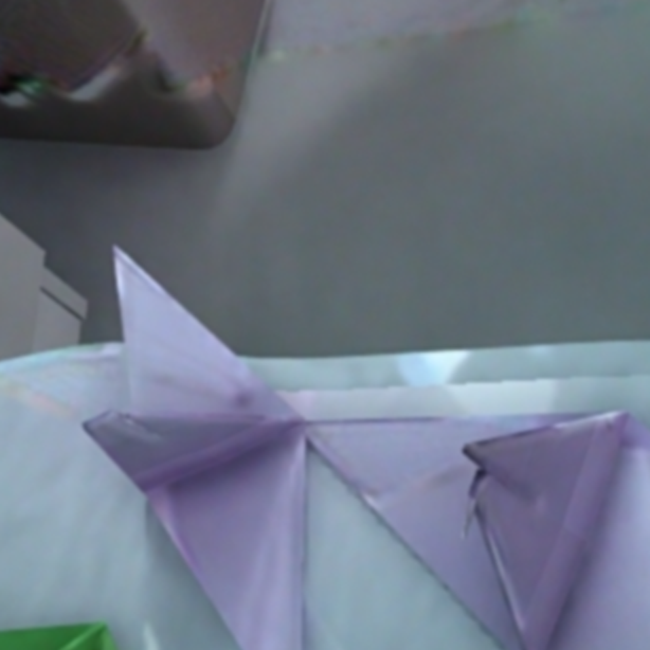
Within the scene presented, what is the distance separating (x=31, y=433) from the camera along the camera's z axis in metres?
0.316

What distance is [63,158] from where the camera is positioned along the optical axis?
0.943 meters

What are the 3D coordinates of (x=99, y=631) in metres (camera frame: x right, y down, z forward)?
(-0.057, 0.077, 0.287)

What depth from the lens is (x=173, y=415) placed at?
24.8 cm

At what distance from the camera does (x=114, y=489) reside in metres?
0.305

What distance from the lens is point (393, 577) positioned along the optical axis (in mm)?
281

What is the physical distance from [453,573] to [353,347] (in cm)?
55.4

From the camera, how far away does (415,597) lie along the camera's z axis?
0.278 meters

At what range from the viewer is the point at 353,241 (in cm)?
85.5

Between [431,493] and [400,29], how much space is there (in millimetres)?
680

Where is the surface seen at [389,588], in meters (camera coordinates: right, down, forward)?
(0.015, 0.063, 0.280)

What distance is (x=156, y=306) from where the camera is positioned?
0.316m

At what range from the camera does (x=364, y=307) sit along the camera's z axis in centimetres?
83.6

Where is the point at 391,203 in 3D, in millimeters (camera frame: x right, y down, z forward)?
(48, -91, 857)
